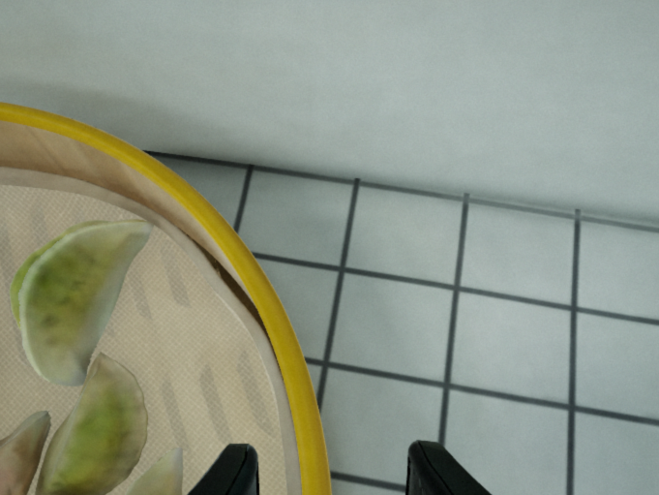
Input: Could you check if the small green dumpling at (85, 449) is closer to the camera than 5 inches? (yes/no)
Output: no
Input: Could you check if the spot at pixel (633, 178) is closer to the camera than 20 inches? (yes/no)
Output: yes
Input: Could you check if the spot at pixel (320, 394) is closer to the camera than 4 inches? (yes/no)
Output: no
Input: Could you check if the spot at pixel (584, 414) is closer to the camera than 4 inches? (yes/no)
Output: no
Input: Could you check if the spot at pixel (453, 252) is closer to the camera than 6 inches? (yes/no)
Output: no
